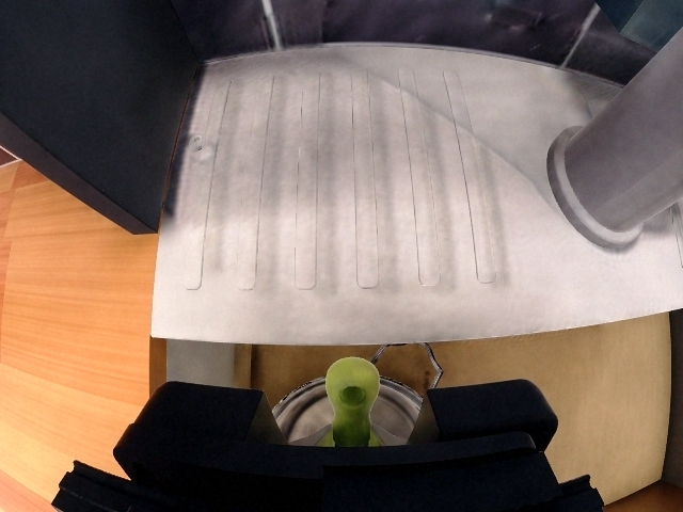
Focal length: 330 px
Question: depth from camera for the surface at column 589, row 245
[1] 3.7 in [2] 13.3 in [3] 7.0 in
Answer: [1] 3.7 in

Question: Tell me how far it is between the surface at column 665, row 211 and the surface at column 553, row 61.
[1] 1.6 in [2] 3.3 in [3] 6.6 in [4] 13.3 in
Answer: [2] 3.3 in

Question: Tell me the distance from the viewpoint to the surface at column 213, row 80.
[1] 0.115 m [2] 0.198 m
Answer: [1] 0.115 m

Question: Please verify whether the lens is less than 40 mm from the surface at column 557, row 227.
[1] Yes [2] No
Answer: [2] No

